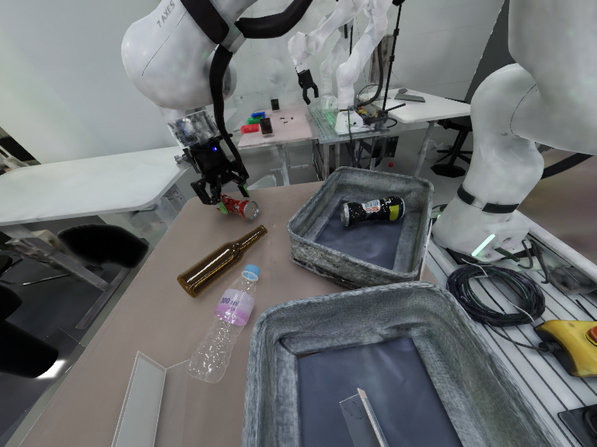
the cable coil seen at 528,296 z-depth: 0.391 m
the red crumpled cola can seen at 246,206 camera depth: 0.479 m
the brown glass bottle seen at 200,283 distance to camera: 0.332 m
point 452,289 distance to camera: 0.424 m
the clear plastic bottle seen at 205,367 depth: 0.228 m
